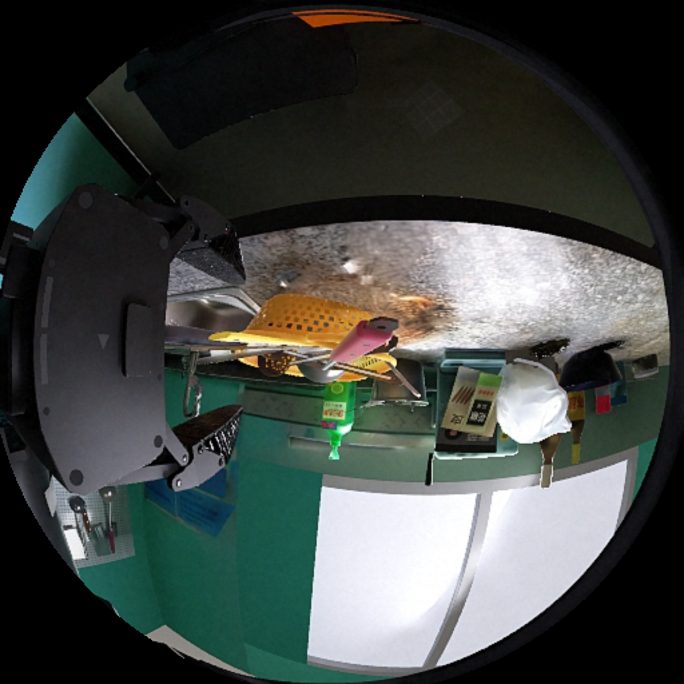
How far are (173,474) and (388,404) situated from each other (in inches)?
25.59

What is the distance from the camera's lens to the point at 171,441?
82 mm

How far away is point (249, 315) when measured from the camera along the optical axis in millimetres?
755

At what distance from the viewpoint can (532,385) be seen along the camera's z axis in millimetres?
401

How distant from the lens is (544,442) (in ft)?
1.539

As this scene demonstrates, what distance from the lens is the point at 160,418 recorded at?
0.210 feet

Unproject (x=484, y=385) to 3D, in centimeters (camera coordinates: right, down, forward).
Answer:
(31.4, 9.6, 46.9)

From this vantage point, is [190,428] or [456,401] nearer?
[190,428]

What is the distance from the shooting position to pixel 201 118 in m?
0.389

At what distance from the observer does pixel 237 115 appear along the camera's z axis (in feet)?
1.335

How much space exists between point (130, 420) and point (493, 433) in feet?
2.090

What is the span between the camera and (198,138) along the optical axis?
45.2 cm

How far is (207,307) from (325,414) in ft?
1.747

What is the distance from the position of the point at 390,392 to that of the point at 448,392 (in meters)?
0.144

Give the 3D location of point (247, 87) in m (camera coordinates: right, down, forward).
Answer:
(-0.232, -0.627, 0.330)

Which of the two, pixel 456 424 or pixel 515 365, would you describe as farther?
pixel 456 424

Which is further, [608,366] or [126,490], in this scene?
[126,490]
